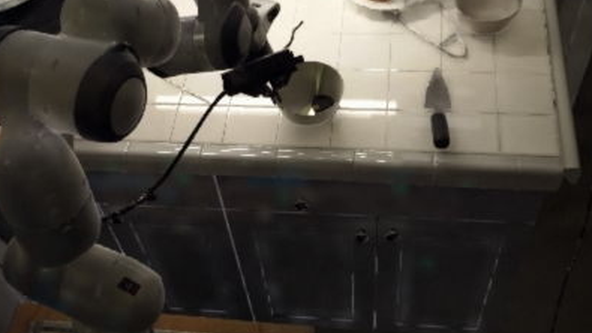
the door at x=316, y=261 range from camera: 183 centimeters
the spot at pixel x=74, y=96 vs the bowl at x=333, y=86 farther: the bowl at x=333, y=86
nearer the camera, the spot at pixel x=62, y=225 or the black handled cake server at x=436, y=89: the spot at pixel x=62, y=225
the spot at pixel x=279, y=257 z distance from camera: 183 centimeters
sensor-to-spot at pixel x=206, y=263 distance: 190 centimeters
